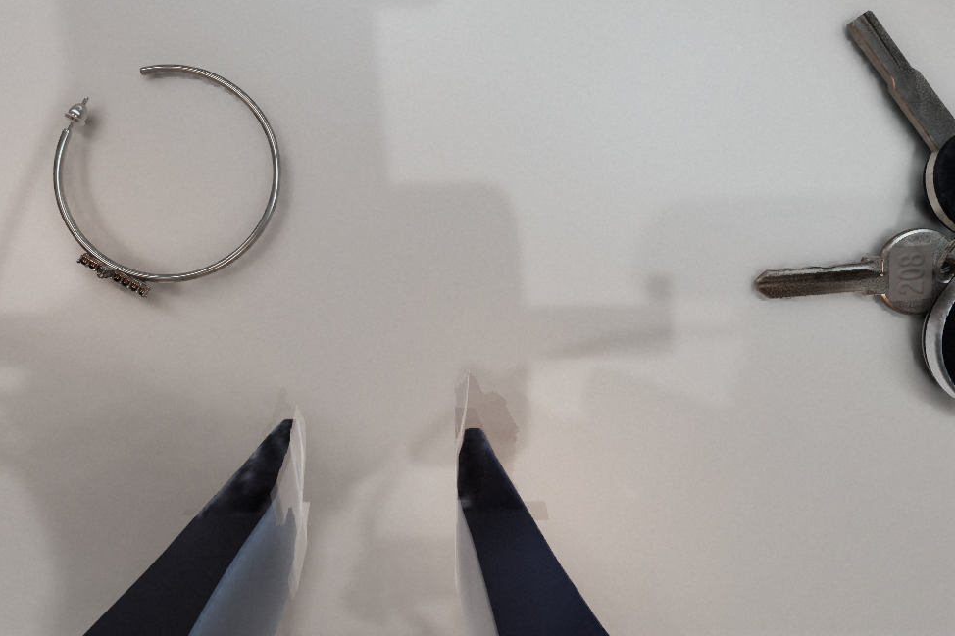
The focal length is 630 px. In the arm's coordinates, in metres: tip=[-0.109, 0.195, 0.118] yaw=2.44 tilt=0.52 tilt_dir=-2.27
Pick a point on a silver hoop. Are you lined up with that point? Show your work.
Silver hoop: pixel (115, 272)
Going straight down, the gripper lands at: (398, 381)
Offset right in the image: about -0.066 m
Offset up in the image: about 0.029 m
Image right, in the arm's axes = (cos(yaw), sin(yaw)) = (cos(2.44), sin(2.44)) = (-0.764, 0.645)
Image up, in the arm's axes = (-sin(yaw), cos(yaw)) = (-0.645, -0.764)
Move = offset right * image right + offset up * image up = -0.066 * (-0.764, 0.645) + 0.029 * (-0.645, -0.764) = (0.032, -0.065) m
Goal = tip + move = (-0.109, 0.195) + (0.032, -0.065) = (-0.077, 0.130) m
Length of the move = sqrt(0.032^2 + (-0.065)^2) = 0.072 m
Lined up (within 0.02 m)? 0.072 >= 0.02, so no
